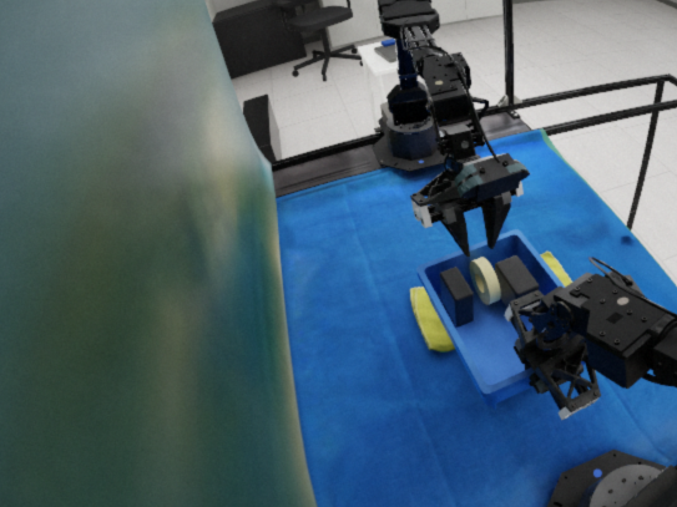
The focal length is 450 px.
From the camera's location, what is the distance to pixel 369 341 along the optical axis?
0.77 metres

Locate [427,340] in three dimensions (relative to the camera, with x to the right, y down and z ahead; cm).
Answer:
(14.4, 14.4, 72.5)

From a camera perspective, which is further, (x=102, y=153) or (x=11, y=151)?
(x=102, y=153)

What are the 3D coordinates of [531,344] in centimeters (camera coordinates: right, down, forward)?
(21.3, 10.3, 46.6)

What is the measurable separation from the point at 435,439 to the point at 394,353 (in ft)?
0.56

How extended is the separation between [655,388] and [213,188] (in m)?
0.76

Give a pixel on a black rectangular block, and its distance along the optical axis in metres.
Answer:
(453, 282), 0.635 metres

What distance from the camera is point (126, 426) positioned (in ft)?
0.89

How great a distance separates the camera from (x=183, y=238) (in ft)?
1.60

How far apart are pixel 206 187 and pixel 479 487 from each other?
0.57m

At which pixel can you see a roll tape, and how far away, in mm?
(486, 285), 632 mm

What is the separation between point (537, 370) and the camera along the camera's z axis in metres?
0.44

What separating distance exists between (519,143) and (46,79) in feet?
3.47

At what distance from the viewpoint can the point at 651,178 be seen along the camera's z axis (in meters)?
1.89

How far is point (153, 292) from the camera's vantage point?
37.7 centimetres

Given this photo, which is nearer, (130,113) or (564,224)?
(130,113)

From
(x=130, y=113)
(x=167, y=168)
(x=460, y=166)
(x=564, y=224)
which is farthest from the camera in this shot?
(x=564, y=224)

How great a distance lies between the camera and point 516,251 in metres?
0.69

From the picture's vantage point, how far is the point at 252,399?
553 mm
